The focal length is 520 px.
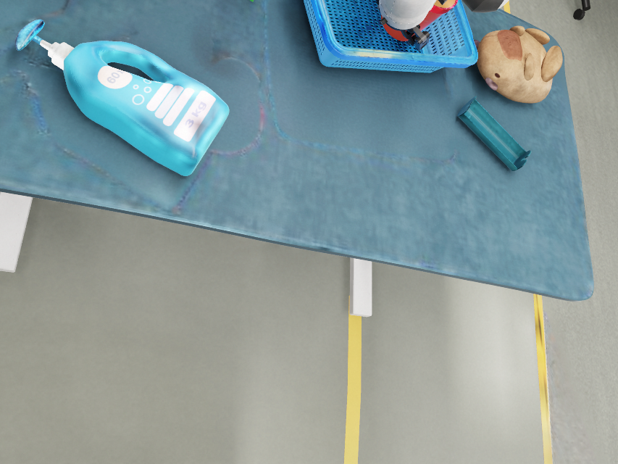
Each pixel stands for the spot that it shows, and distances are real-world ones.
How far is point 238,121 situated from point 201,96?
0.112m

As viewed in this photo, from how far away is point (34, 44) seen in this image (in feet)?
2.469

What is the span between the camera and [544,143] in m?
1.191

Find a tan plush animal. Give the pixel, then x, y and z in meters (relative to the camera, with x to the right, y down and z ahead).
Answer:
[503,62], at (0.408, -0.355, 1.072)

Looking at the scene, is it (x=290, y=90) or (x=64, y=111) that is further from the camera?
(x=290, y=90)

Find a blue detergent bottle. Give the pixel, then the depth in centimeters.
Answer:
(172,122), 72.4 centimeters

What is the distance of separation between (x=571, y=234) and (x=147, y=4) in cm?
97.4

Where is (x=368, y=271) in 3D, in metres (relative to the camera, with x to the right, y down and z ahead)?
(0.198, 0.131, 1.714)

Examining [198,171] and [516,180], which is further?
[516,180]

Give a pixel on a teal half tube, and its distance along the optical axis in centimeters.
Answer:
[494,134], 110.8 centimeters

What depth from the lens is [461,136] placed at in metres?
1.078

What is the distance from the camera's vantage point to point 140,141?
2.404 ft

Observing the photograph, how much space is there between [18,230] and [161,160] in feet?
2.505

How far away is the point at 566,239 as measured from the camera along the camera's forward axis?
1.126 m

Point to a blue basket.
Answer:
[429, 63]

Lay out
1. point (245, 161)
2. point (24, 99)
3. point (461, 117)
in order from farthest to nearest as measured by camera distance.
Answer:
point (461, 117) > point (245, 161) > point (24, 99)

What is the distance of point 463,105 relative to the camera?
110.8cm

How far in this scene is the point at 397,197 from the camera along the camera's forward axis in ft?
3.136

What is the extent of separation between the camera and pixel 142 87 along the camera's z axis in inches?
28.37

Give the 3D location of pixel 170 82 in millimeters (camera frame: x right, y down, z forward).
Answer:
(-199, -216, 752)

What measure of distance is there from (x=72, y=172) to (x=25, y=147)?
2.56 inches
